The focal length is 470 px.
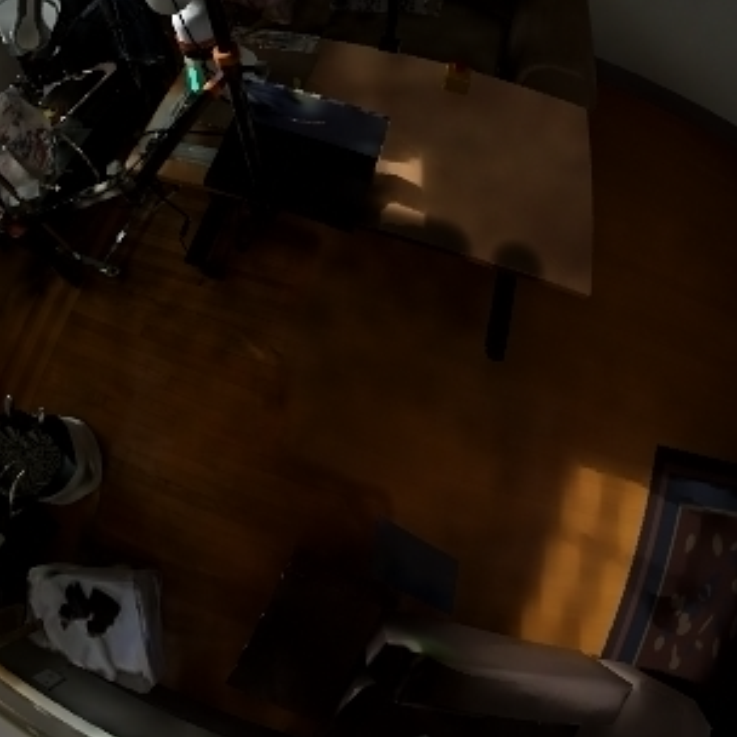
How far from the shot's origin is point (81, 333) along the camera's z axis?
1602mm

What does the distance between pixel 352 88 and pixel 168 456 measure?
1347 mm

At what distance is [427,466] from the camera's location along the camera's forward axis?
1.612 metres

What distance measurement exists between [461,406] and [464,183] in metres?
0.846

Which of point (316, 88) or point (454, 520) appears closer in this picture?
point (316, 88)

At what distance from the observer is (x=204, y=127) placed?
103.6 centimetres

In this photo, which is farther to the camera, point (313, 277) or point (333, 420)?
point (313, 277)

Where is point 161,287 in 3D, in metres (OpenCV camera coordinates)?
(-0.805, -0.308, 1.673)

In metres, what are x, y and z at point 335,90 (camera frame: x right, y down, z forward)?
(-0.061, -0.734, 1.091)

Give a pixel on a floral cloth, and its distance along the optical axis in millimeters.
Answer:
[13,115], 904 millimeters

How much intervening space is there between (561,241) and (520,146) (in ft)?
0.926

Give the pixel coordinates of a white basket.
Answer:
(66, 476)

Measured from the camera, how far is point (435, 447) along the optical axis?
1629 millimetres

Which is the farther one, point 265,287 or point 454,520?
point 265,287

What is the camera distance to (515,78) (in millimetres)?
1314

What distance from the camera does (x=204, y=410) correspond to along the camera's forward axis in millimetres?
1587

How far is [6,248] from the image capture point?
5.367 feet

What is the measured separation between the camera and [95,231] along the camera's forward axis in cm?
170.2

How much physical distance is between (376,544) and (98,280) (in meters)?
1.491
